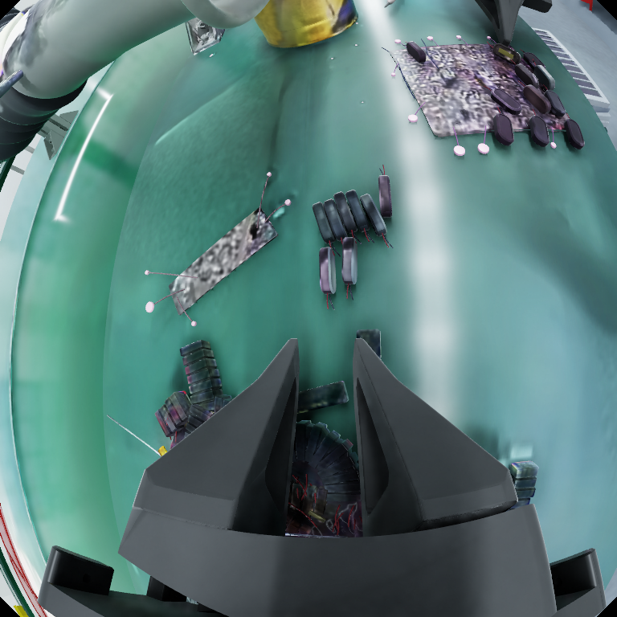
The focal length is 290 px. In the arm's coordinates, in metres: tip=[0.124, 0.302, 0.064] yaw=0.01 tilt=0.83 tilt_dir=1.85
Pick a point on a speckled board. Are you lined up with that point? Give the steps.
Speckled board: at (448, 75)
Spot straight below the gripper: (337, 351)
Offset right in the image ≈ 0.081 m
Offset up in the image ≈ 0.167 m
Image right, in the arm's axes = (cos(yaw), sin(yaw)) = (cos(0.01), sin(0.01)) = (1.000, 0.010)
Image up, in the arm's axes = (-sin(yaw), cos(yaw)) = (-0.010, 1.000)
Move = offset right * image right + offset up * image up = 0.081 * (1.000, 0.010) + 0.167 * (-0.010, 1.000) = (0.079, 0.168) m
New position = tip + move = (0.124, 0.302) + (0.079, 0.168) = (0.203, 0.470) m
Length of the move = sqrt(0.079^2 + 0.168^2) = 0.186 m
Lined up (within 0.02 m)? 0.186 >= 0.02, so no
